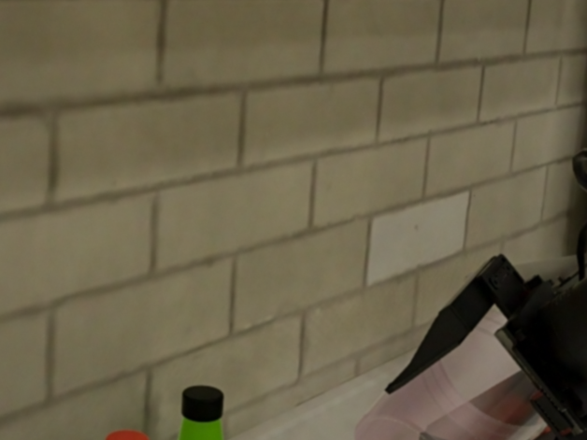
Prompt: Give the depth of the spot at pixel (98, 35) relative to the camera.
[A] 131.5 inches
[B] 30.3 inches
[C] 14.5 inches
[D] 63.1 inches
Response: [B] 30.3 inches

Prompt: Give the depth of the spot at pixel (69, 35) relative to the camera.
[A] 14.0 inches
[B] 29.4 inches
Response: [B] 29.4 inches

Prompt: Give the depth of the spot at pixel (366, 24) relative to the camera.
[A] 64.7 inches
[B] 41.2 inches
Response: [B] 41.2 inches

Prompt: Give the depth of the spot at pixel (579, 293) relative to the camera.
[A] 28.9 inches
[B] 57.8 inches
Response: [A] 28.9 inches

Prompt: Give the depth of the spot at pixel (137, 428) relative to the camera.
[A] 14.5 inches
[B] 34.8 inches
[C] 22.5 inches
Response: [B] 34.8 inches

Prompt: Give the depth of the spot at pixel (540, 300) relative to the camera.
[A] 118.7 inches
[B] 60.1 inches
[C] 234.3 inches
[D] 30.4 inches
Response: [D] 30.4 inches

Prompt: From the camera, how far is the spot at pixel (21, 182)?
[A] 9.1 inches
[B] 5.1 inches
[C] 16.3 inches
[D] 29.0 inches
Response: [D] 29.0 inches

